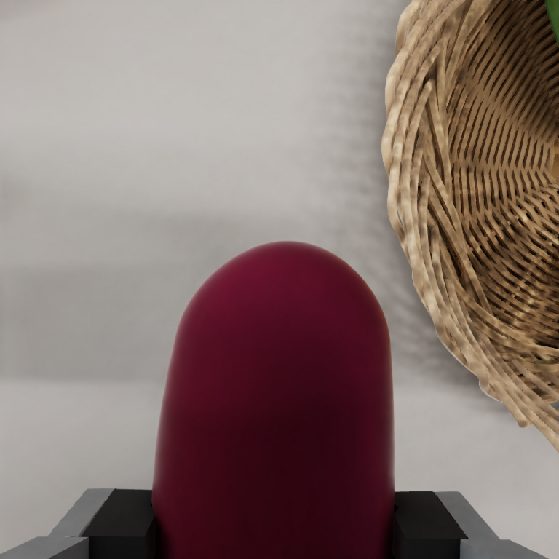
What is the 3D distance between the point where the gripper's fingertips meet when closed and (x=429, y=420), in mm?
122

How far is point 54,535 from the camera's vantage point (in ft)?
0.213

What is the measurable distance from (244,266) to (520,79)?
159 millimetres

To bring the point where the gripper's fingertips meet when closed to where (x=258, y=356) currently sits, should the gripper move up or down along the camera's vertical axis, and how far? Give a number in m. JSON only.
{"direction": "up", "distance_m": 0.035}

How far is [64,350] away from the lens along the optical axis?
0.181m

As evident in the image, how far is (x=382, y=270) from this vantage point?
7.31 inches

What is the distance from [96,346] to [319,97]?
0.138 meters

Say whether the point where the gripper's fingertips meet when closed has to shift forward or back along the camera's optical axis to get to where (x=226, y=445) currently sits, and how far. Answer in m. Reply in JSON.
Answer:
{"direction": "back", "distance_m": 0.020}

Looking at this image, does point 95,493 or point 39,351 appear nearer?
point 95,493

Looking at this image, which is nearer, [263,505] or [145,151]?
[263,505]

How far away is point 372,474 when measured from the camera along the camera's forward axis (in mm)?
68

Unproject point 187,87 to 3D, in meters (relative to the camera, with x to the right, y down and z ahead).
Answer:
(-0.038, -0.079, 0.181)

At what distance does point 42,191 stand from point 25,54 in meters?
0.055

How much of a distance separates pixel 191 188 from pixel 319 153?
0.055 meters

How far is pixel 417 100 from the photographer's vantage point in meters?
0.163

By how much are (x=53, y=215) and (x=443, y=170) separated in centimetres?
15.5

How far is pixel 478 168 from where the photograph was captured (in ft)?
0.580

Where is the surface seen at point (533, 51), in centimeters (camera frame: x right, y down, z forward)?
(10.0, -9.0, 17.3)

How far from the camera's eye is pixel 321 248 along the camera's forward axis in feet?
0.262

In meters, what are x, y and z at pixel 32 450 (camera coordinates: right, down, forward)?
(-0.102, 0.071, 0.181)

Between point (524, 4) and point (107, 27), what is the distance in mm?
164

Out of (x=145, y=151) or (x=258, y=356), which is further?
(x=145, y=151)

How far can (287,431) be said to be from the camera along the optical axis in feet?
0.211

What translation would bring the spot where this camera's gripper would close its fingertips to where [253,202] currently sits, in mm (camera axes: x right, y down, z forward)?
(-10, -79, 98)

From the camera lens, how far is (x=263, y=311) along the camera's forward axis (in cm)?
6.8
